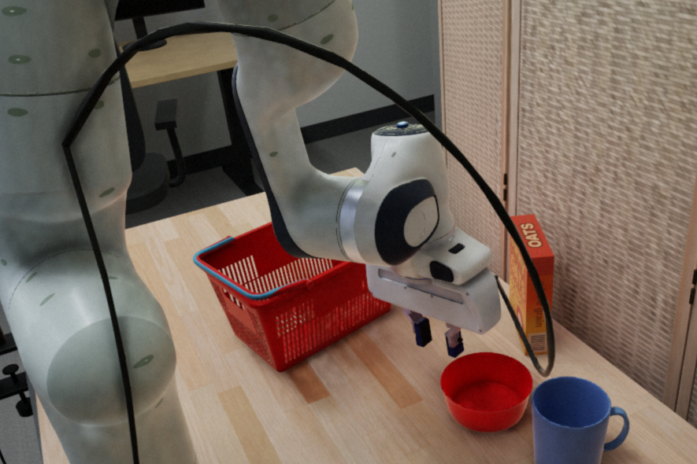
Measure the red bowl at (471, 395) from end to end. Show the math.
Real size ≈ 11.5 cm
Endpoints: (443, 392), (529, 392)
Apparent size = 529 - 443 = 86 px
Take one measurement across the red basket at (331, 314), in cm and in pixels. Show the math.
Real size ≈ 22.8 cm
Endpoints: (259, 226), (328, 346)
Apparent size = √((328 - 259)² + (346 - 226)²) = 138 px
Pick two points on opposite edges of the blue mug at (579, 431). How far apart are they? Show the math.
Real size ≈ 11.2 cm
Endpoints: (533, 431), (628, 431)
Apparent size = 628 - 533 = 95 px
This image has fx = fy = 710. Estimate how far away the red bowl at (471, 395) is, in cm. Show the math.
Depth = focal length × real size / apparent size = 710 × 11.5 / 86 = 94.9 cm
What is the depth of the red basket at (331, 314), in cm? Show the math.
Depth = focal length × real size / apparent size = 710 × 22.8 / 138 = 117.3 cm
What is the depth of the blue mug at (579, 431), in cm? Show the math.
Depth = focal length × real size / apparent size = 710 × 11.2 / 95 = 83.7 cm
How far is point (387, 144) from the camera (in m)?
0.788
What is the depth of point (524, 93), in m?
1.051
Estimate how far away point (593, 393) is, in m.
0.850
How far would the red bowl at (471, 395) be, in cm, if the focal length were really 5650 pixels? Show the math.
Depth = focal length × real size / apparent size = 5650 × 11.5 / 86 = 755.5 cm
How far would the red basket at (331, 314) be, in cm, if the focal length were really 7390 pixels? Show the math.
Depth = focal length × real size / apparent size = 7390 × 22.8 / 138 = 1221.0 cm
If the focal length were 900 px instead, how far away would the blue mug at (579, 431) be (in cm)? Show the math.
Depth = focal length × real size / apparent size = 900 × 11.2 / 95 = 106.1 cm
